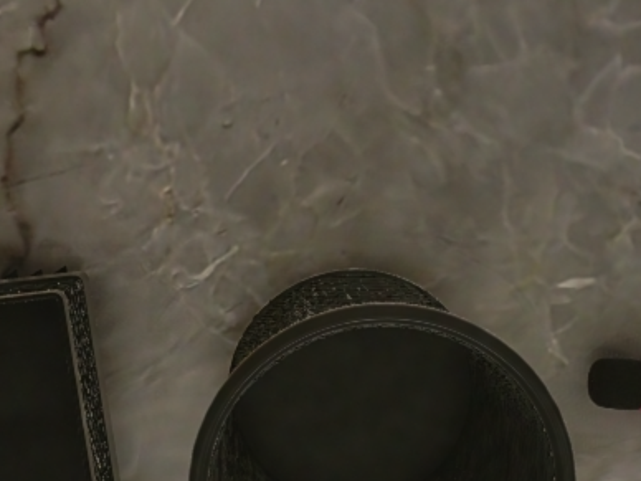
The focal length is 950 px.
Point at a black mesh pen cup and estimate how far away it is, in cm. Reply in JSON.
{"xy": [365, 394], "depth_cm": 31.0}
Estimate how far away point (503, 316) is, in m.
0.31
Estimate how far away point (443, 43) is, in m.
0.29
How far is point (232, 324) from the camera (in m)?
0.31
